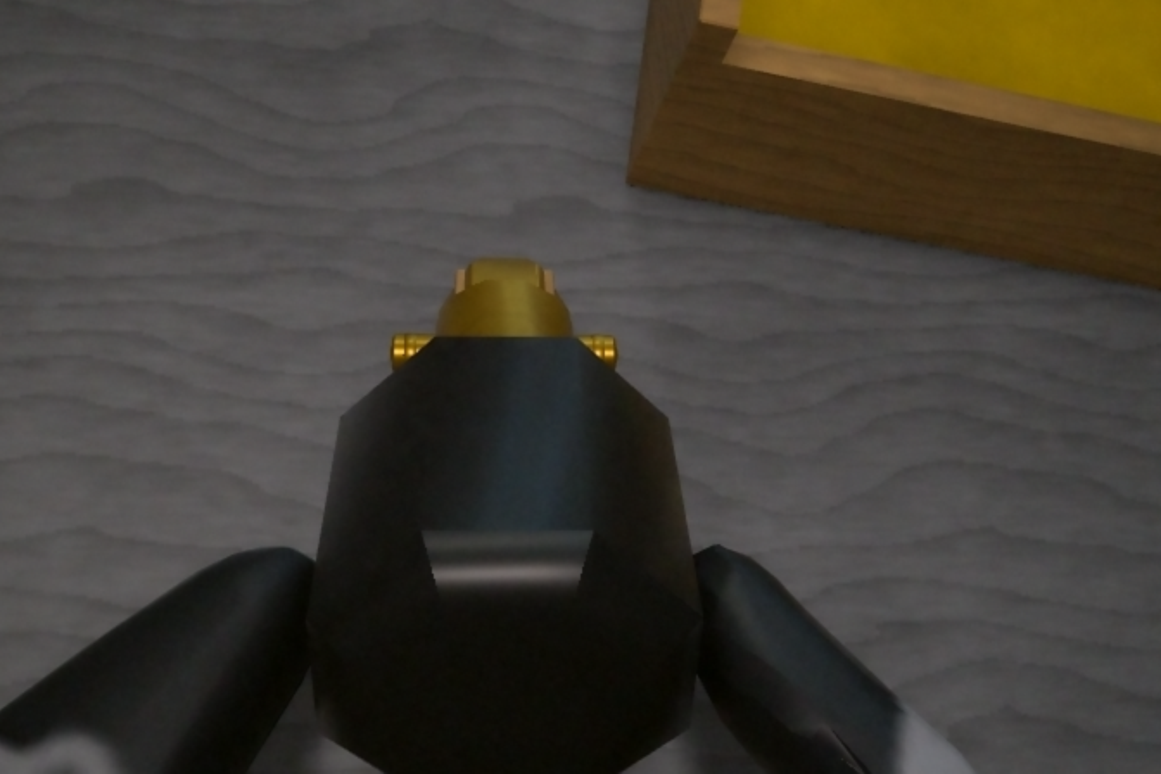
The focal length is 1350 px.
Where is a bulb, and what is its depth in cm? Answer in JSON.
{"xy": [453, 494], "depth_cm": 9.3}
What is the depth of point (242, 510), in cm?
18.2
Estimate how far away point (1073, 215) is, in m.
0.198
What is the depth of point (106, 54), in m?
0.200
